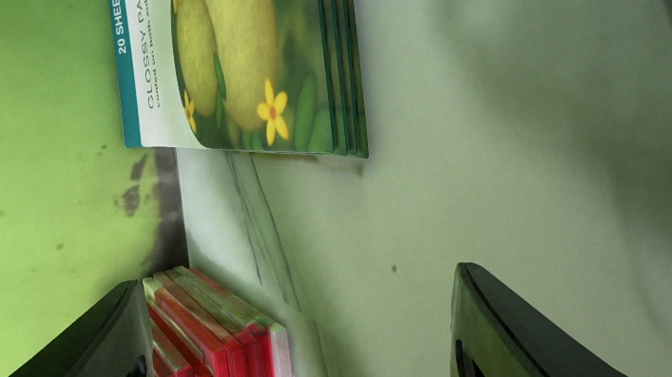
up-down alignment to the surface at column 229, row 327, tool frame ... 21 centimeters down.
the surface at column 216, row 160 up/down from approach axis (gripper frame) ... 15 centimeters down.
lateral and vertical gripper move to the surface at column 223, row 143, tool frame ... 4 centimeters left and 9 centimeters down.
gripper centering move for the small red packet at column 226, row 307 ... 5 centimeters left and 22 centimeters down.
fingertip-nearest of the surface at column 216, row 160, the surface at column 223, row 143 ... The surface at column 223, row 143.
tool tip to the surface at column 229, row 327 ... 29 centimeters.
